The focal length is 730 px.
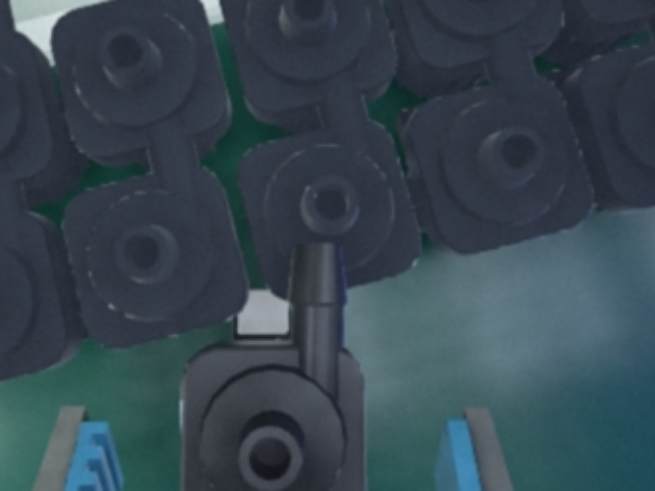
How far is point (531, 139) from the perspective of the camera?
167 millimetres

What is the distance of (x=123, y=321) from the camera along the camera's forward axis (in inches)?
6.85

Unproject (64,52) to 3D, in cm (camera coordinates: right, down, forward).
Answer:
(-6.6, -4.8, 17.8)

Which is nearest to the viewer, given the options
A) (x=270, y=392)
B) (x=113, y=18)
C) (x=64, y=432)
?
(x=64, y=432)

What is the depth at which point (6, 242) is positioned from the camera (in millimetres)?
173

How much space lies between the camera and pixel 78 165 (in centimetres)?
21.9

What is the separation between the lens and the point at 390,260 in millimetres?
178

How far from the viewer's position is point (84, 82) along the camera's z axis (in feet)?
0.571

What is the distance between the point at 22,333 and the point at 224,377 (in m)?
0.051

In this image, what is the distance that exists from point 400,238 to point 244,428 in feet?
0.193

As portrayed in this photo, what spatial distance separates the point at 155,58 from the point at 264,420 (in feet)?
0.283

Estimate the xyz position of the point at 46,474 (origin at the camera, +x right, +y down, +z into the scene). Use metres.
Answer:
(-0.039, 0.032, 0.102)

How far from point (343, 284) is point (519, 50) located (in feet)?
0.244

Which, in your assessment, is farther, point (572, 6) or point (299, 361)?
point (572, 6)

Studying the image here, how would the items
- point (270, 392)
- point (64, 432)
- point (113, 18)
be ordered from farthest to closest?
point (113, 18) → point (270, 392) → point (64, 432)

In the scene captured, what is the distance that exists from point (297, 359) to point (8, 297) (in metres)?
0.070

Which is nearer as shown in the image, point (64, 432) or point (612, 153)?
point (64, 432)

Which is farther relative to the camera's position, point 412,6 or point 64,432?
point 412,6

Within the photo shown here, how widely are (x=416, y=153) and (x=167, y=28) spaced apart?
0.069 m

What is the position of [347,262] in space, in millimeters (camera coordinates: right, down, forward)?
(5, 4, 174)

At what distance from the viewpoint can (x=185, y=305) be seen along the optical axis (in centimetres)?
17.2

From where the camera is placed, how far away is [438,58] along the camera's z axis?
0.182 metres

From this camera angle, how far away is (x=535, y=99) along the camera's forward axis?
0.181 meters
